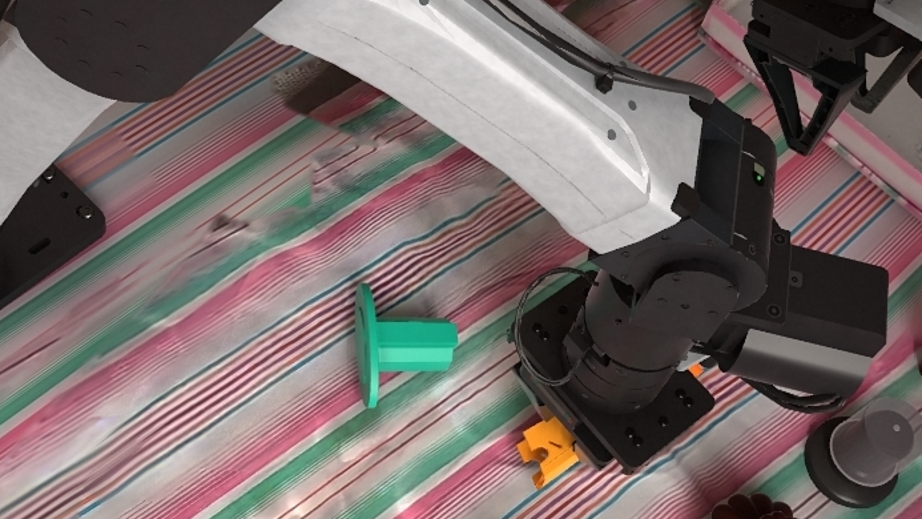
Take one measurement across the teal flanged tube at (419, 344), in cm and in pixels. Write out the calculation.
Physical size: about 6.4 cm
Opposite edges: (355, 344), (457, 344)
Apparent size = 457 - 355 = 102 px
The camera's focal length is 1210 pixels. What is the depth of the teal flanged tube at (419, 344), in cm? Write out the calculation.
Depth = focal length * physical size / apparent size = 1210 * 6.4 / 102 = 75.9 cm
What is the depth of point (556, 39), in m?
0.43
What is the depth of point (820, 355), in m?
0.55
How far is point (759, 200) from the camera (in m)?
0.49
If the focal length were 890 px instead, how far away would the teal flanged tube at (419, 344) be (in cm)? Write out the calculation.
Depth = focal length * physical size / apparent size = 890 * 6.4 / 102 = 55.8 cm
